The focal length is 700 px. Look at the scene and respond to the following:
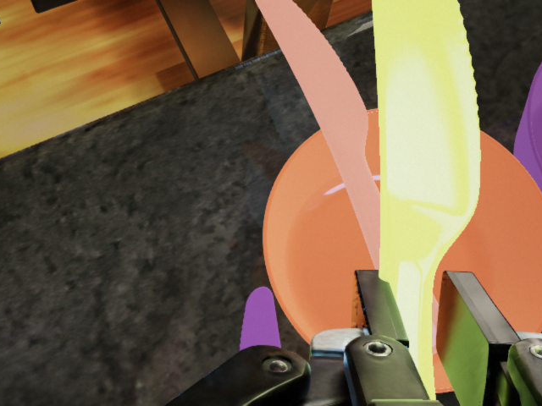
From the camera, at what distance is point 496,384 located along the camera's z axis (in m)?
0.132

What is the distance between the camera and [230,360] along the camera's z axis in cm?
11.9

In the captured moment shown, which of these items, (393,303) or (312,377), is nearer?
(312,377)

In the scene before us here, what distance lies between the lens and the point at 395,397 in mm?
109

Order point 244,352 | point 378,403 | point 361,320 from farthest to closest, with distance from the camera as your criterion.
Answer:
1. point 361,320
2. point 244,352
3. point 378,403

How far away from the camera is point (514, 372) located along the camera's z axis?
0.121 meters

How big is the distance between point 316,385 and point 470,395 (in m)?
0.039

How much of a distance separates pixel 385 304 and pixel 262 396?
0.155 feet

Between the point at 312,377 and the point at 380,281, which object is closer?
the point at 312,377

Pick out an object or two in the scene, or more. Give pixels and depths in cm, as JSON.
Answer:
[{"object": "pink utensil", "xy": [314, 72], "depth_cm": 28.7}]

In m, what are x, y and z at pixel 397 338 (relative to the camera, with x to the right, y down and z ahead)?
(0.024, 0.026, 0.133)

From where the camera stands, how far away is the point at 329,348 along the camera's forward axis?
5.27 inches

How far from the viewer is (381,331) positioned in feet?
0.444

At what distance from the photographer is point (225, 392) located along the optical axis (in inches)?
4.29

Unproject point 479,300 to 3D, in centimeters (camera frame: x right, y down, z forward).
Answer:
(4.5, 2.1, 15.0)

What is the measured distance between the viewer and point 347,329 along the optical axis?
143 mm
